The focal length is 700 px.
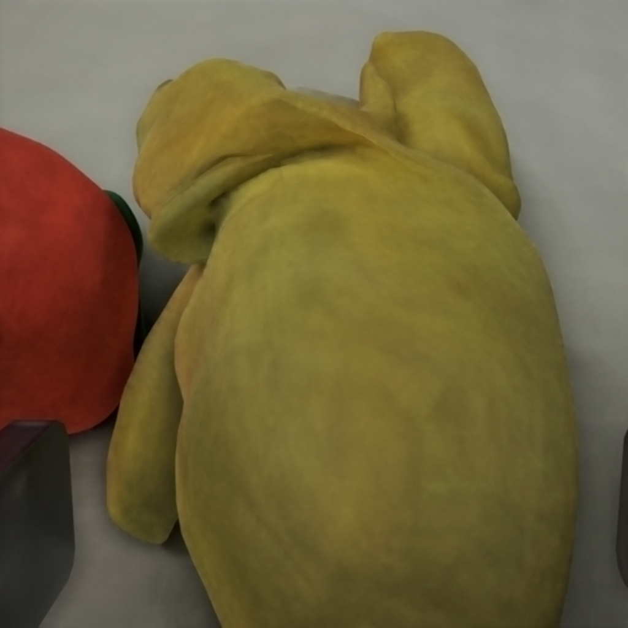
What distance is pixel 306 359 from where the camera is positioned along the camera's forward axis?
78 mm

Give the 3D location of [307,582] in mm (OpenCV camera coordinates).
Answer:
(-1, 27, 70)

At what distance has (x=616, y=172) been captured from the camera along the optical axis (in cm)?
17.0

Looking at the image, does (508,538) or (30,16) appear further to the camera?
(30,16)

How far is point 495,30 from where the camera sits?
20.0 centimetres

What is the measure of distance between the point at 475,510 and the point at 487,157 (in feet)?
0.22

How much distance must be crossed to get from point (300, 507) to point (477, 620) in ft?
0.07

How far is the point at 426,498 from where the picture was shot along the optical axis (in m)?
0.07

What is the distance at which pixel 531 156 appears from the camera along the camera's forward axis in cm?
17.3

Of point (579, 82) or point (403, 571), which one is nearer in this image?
point (403, 571)

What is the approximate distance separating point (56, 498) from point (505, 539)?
0.05 m

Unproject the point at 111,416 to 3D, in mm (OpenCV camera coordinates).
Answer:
(-39, 20, 134)

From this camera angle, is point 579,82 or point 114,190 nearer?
point 114,190

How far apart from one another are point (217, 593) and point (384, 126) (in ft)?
0.23

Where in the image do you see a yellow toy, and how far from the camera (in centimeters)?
(328, 369), 7.7 centimeters

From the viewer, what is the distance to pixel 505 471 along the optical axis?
75mm

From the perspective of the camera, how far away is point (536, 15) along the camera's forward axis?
20.4 cm

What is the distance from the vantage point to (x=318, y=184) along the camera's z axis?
97 mm
